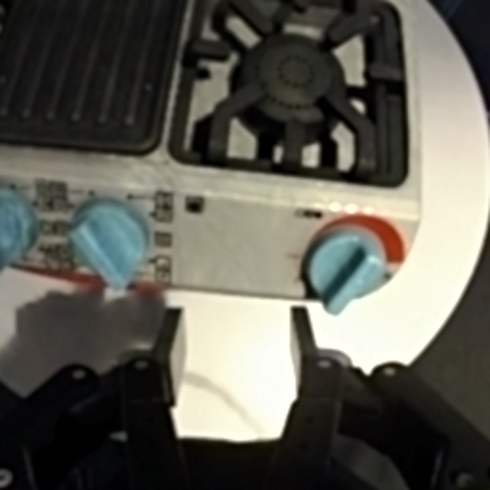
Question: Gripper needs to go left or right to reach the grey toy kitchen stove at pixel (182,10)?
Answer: Left.

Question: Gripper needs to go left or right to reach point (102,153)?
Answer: Left.

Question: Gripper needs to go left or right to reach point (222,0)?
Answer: Left.

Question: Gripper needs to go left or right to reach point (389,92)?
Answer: Right.

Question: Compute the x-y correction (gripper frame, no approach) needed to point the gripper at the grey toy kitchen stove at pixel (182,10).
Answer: 3.0 centimeters to the left, 13.2 centimeters up.

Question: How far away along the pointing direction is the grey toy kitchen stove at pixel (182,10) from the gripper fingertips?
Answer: Around 9.6 centimeters.

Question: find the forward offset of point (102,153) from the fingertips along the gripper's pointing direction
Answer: Around 5.7 centimeters.

